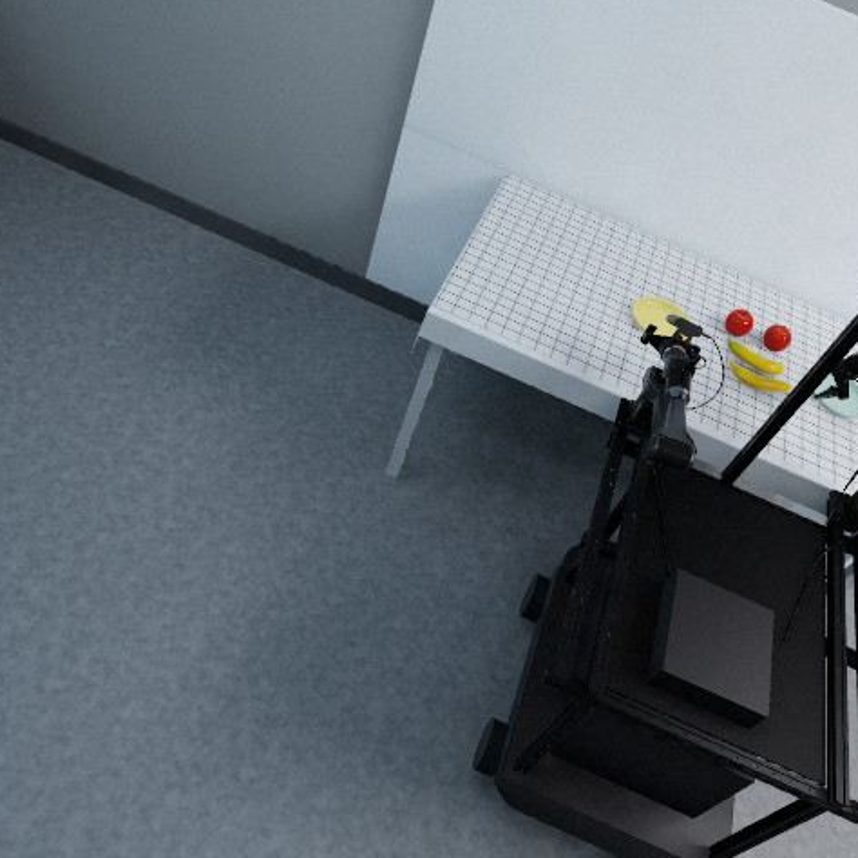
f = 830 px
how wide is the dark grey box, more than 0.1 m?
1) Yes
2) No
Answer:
1
